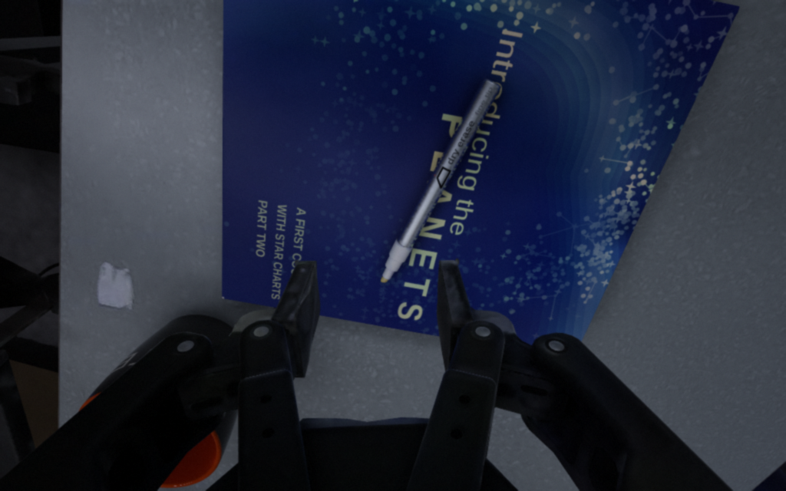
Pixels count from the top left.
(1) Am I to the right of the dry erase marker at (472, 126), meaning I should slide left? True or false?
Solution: false
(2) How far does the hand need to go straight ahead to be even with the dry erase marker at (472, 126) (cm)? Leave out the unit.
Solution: 8.0
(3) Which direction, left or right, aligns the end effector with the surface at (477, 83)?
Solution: right
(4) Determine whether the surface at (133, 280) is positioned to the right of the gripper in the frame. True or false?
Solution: false
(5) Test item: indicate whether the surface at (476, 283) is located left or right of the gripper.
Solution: right
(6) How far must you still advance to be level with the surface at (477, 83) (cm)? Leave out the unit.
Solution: 8.9
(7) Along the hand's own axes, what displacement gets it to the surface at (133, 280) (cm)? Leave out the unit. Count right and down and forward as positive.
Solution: (-18.3, 8.0, 13.2)
